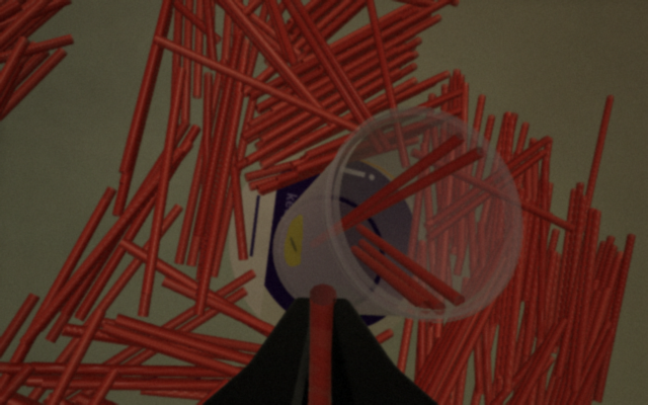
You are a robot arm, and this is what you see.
Operator: Find which of the spot at pixel [363, 377] and the red straw located at [94, 218] lies farther from the camera.
Robot: the red straw located at [94, 218]
Operator: Find which of the spot at pixel [303, 353] and the spot at pixel [92, 165] lies farther from the camera.
Robot: the spot at pixel [92, 165]
Operator: Find which of the spot at pixel [630, 354] and the spot at pixel [107, 135] lies farther from the camera.
Robot: the spot at pixel [630, 354]
